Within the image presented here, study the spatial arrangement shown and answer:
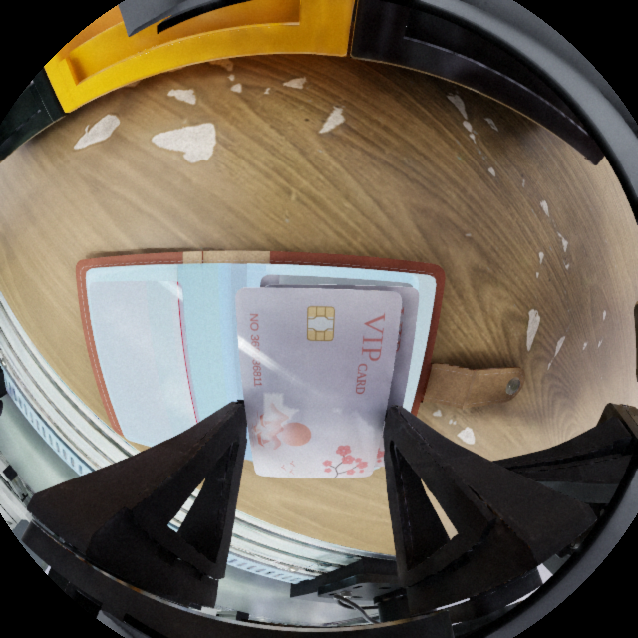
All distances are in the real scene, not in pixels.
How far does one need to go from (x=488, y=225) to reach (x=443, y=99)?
0.061 m

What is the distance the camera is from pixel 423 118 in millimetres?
77

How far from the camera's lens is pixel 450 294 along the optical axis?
98 millimetres

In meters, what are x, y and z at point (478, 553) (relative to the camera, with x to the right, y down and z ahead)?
(0.031, 0.046, 0.028)

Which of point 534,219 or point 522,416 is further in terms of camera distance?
point 522,416

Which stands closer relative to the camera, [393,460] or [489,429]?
[393,460]

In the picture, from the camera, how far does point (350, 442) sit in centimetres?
9.6

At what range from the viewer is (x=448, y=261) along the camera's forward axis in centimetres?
9.4

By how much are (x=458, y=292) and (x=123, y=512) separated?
0.125 m

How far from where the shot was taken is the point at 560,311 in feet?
0.330

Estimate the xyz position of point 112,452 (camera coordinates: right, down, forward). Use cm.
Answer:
(-15.3, 9.8, 12.8)

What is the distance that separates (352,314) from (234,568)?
0.318 meters

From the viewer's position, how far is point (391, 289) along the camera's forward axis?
8.4cm

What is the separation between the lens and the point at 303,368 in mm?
87

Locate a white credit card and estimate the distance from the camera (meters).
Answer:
[295,409], 0.091 meters

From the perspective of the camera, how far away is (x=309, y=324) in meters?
0.083

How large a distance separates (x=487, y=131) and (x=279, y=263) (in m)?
0.113

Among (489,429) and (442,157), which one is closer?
(442,157)
